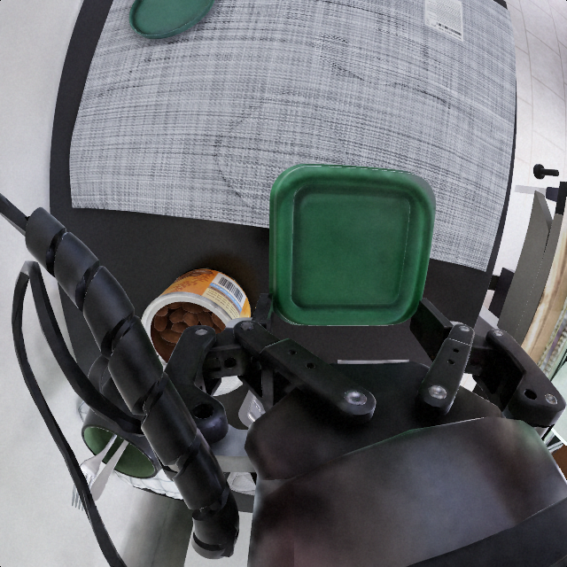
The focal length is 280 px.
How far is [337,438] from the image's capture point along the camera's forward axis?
0.06m

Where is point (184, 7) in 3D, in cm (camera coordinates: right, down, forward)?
(-9.2, -25.7, 15.2)

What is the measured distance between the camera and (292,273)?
0.15 m

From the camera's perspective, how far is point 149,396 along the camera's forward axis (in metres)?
0.05

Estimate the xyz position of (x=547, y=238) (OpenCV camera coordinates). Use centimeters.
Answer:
(42.3, -7.2, 29.2)

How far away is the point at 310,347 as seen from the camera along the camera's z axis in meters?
0.27

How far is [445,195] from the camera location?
8.41 inches

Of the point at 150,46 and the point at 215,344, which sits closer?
the point at 215,344

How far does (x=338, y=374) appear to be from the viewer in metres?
0.08

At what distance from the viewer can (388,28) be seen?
16.1 centimetres

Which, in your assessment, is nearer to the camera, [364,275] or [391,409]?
[391,409]

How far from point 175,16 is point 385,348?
398 millimetres

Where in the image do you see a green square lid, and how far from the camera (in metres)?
(327,266), 0.144 metres

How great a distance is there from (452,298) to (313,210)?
0.21 metres

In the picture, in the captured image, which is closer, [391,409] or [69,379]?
[69,379]

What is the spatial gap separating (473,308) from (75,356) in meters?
0.50

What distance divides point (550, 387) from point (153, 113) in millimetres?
316

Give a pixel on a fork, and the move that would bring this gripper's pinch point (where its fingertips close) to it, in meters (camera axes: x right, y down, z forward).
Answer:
(87,467), offset (-0.245, 0.183, 0.025)

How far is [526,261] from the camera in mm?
338
